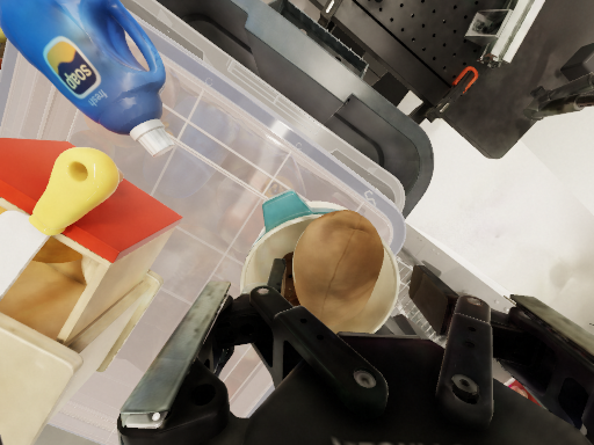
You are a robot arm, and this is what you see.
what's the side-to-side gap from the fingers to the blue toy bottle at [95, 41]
Should be 16.4 cm left.
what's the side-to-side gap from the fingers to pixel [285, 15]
Should be 5.1 cm left.
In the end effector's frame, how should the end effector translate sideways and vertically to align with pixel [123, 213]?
You'd move 15.7 cm left and 3.1 cm up.
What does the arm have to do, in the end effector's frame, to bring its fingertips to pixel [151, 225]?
Move 14.3 cm left, 2.0 cm up and 3.0 cm forward.
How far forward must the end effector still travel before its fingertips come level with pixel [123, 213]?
Something like 2.2 cm.
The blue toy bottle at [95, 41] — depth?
Roughly 16.6 cm.
